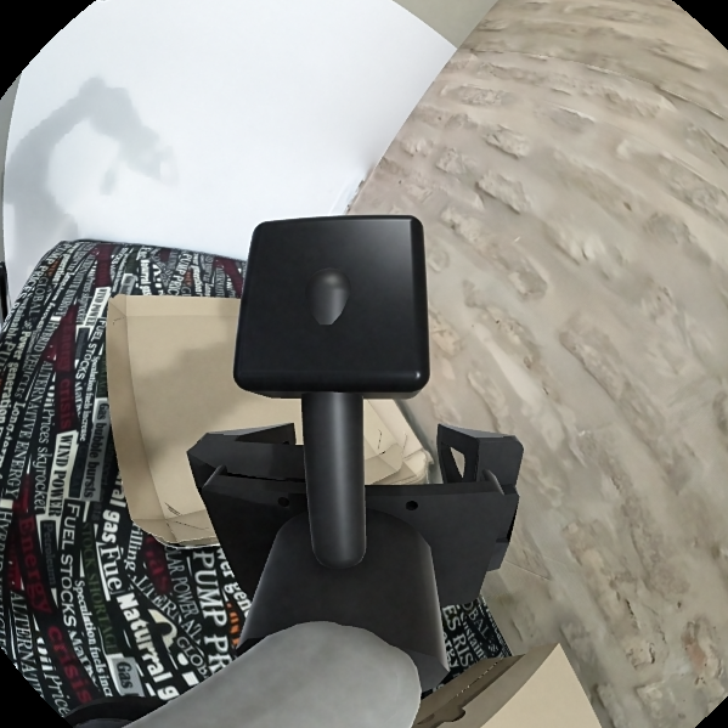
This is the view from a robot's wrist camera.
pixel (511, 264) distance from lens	0.453 m
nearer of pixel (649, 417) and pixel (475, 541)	pixel (475, 541)
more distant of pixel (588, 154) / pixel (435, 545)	pixel (588, 154)
